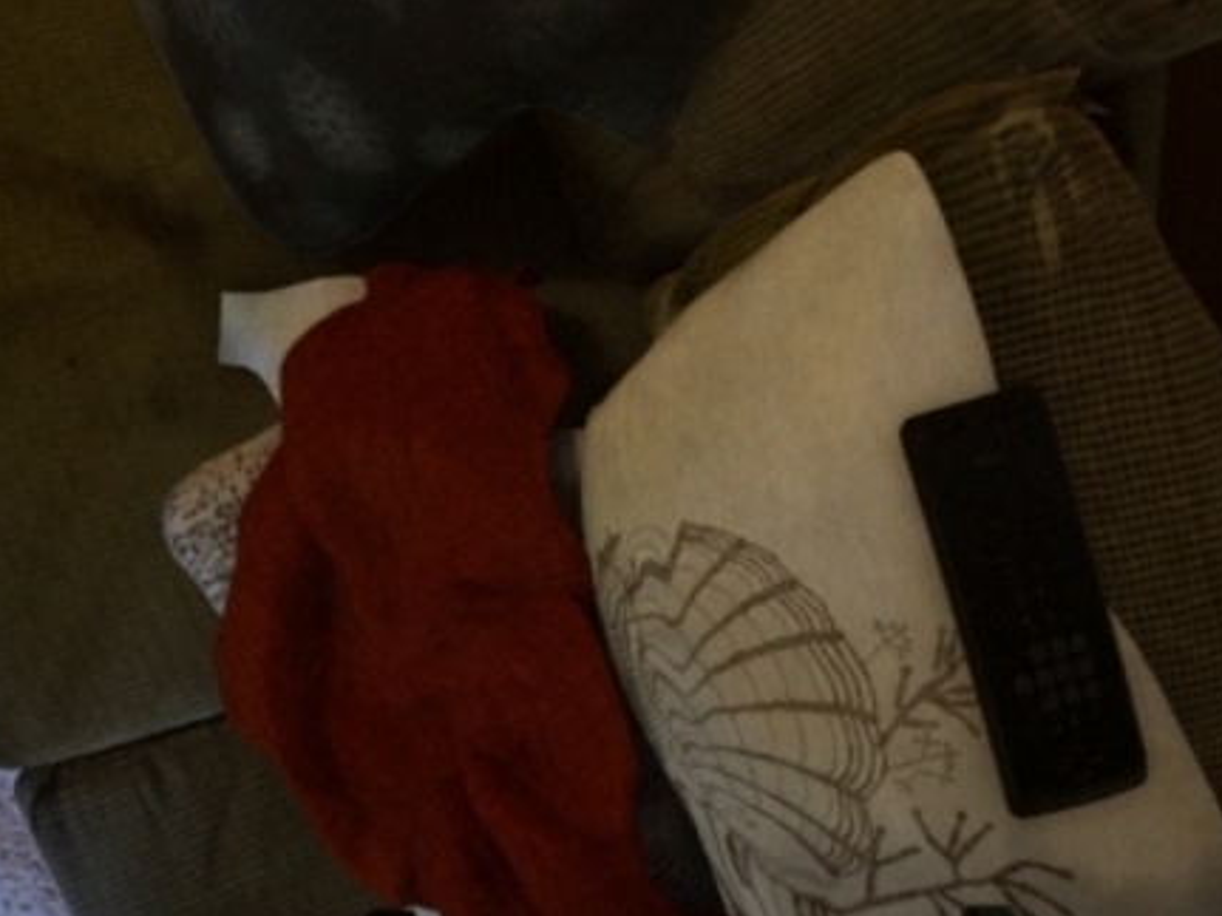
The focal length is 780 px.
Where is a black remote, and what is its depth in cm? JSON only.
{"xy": [1087, 713], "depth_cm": 28.4}
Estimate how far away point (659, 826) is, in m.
0.594
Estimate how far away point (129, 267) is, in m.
0.604
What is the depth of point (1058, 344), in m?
0.326
